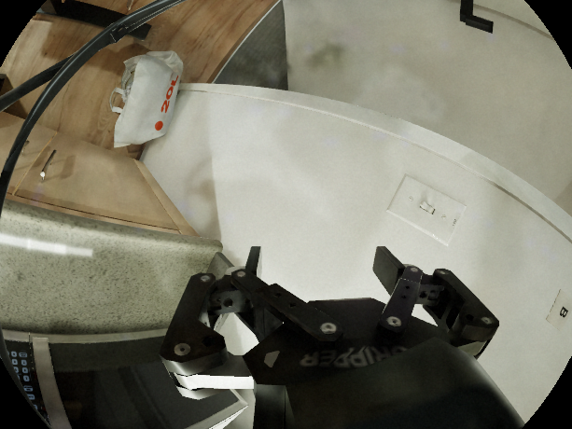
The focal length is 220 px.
Query: Depth reading at point (216, 266)?
Result: Close to 47.0 centimeters.
Query: What's the range from the camera to the white plastic bag near (140, 109)?
Result: That's 63.2 centimeters.
Query: Estimate how far from the lens the wall light switch near (403, 207) is.
Result: Maybe 30.6 centimeters.
Query: Tell me the distance from the camera to point (440, 159).
Result: About 28.7 centimeters from the camera.
Query: Is point (288, 78) more in the foreground than point (231, 161)? Return a boolean.
Result: False
Query: Compare the depth of point (145, 93) and point (234, 68). Which is farther?
Result: That would be point (234, 68).
Query: what is distance of point (335, 2) to the camera
Result: I'd estimate 78.6 centimeters.
